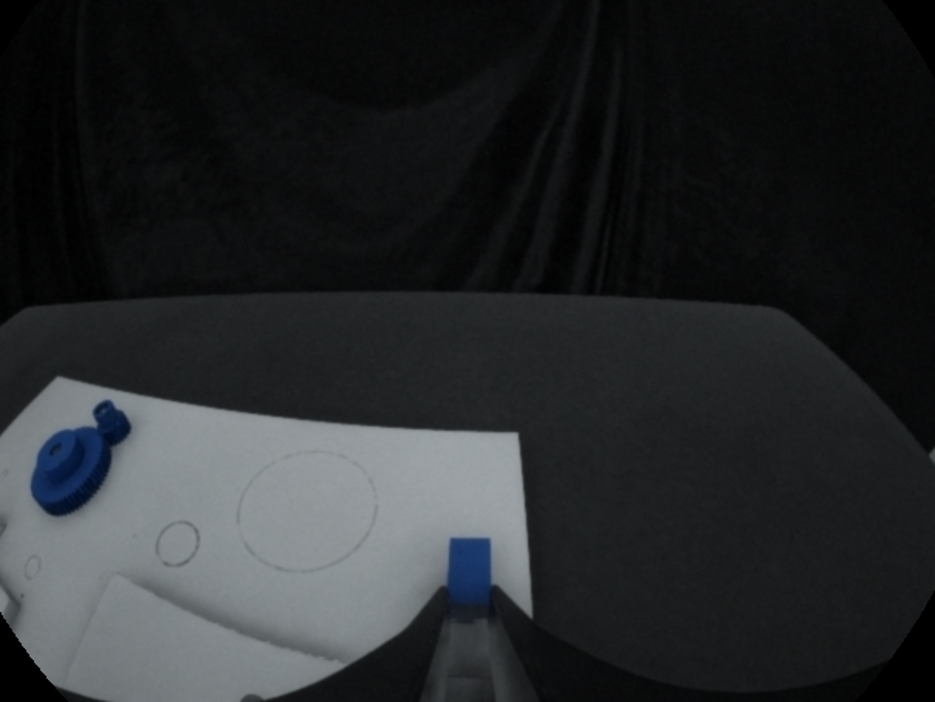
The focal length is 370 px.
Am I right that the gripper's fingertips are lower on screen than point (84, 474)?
Yes.
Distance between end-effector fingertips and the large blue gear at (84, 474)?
About 7.7in from the large blue gear at (84, 474).
